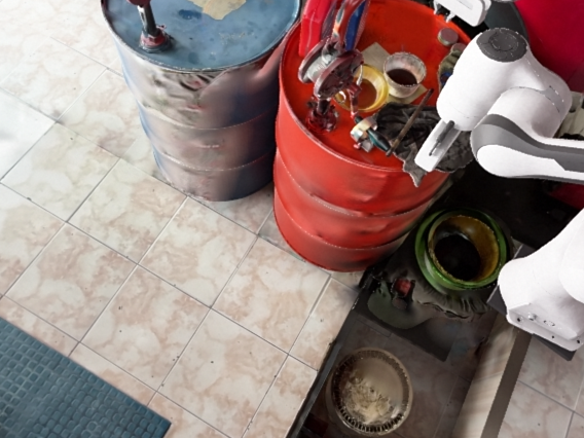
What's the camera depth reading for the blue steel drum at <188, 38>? 1.49 m.
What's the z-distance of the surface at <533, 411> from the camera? 1.99 m.
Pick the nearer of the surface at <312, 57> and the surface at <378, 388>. The surface at <312, 57>.
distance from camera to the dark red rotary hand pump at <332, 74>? 1.12 m.
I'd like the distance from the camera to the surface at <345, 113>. 1.40 m.
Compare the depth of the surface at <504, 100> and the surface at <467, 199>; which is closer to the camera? The surface at <504, 100>.
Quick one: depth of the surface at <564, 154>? 0.71 m.
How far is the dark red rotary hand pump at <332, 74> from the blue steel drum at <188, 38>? 0.56 m.
